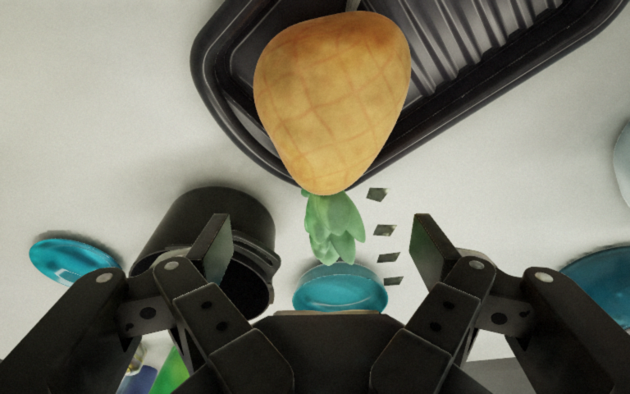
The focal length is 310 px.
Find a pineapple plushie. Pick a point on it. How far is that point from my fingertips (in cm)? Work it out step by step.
Where the fingertips would meet: at (320, 219), depth ≈ 15.8 cm
Pineapple plushie: at (339, 61), depth ≈ 14.4 cm
Forward = object depth − fingertip depth = 14.4 − 15.8 = -1.4 cm
Right of the fingertips ≈ 0.8 cm
Down from the fingertips ≈ -7.6 cm
Total distance = √(forward² + right² + down²) = √((-1.4)² + 0.8² + (-7.6)²) = 7.8 cm
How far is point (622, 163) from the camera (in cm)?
24.9
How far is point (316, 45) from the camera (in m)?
0.15
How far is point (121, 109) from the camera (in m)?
0.24
